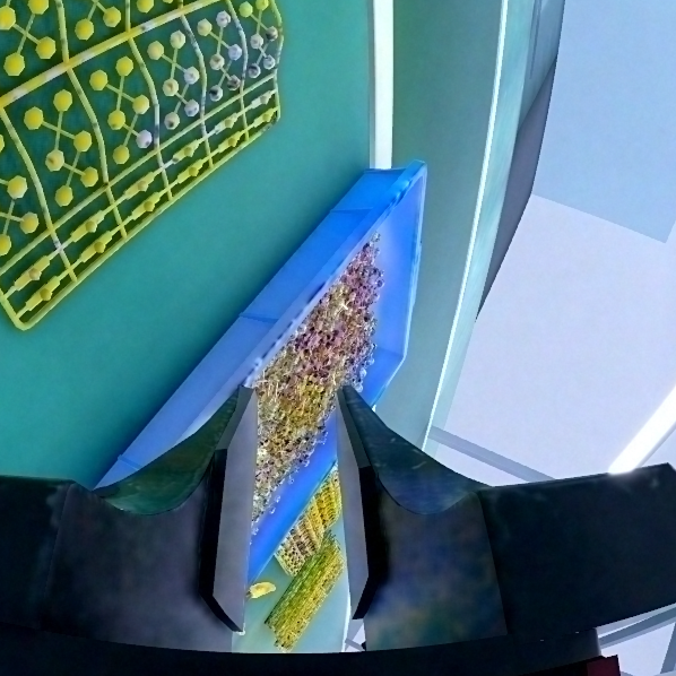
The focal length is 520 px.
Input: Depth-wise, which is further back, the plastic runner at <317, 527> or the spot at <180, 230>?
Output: plastic runner at <317, 527>
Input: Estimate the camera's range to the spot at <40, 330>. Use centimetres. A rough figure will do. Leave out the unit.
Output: 22
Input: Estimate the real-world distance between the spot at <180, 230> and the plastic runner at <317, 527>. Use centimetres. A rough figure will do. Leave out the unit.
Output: 65
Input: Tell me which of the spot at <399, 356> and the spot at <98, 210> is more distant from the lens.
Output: spot at <399, 356>
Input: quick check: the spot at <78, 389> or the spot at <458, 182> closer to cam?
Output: spot at <78, 389>
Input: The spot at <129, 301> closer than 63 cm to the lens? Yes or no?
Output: yes
